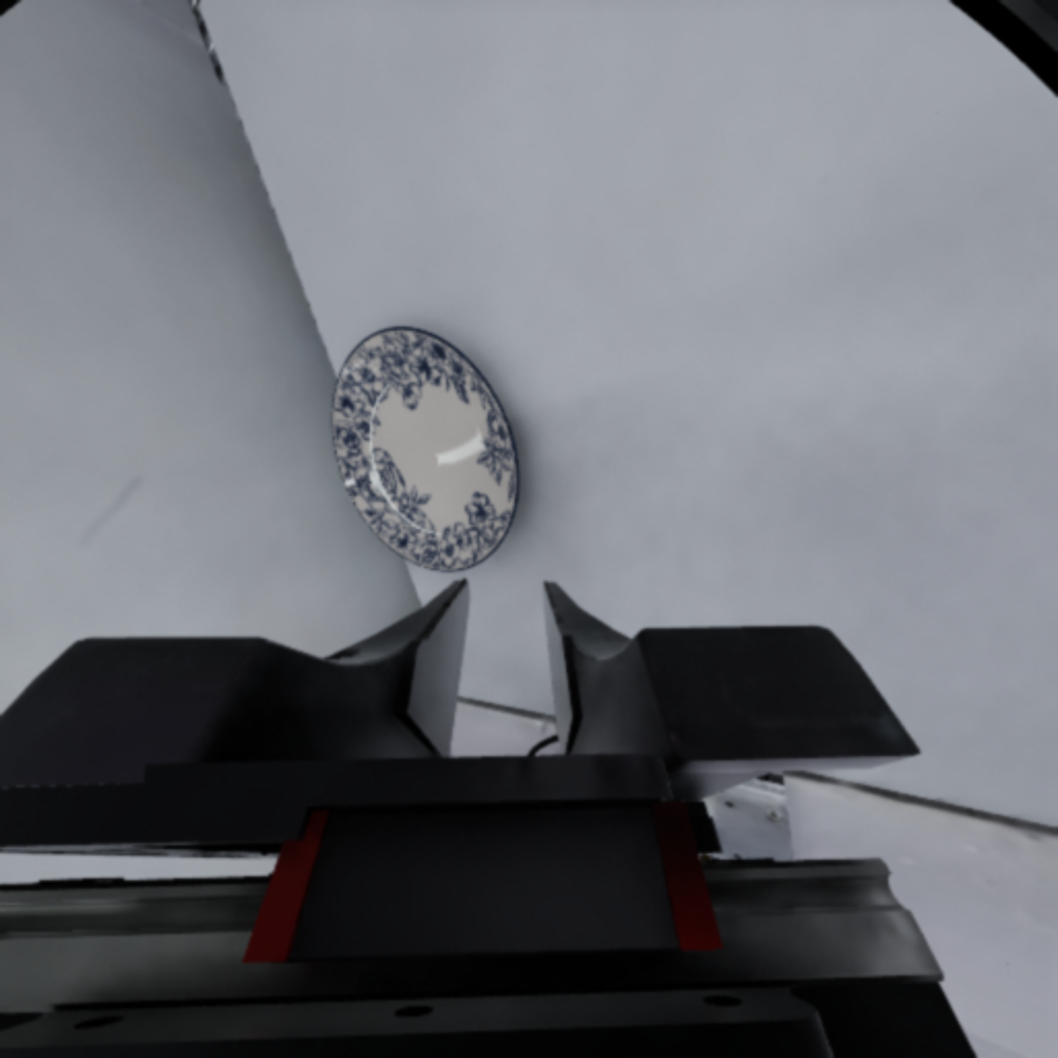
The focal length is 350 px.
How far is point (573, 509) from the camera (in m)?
0.294
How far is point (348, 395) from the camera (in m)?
0.341
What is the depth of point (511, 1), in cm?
20.0
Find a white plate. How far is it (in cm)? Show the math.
Location: (453, 437)
Opposite edges: (368, 336), (481, 561)
Apparent size = √((481 − 368)² + (561 − 336)²) = 252 px
Actual size ≈ 21.7 cm
Distance from the camera = focal length × actual size / apparent size = 350 × 21.7 / 252 = 30.1 cm
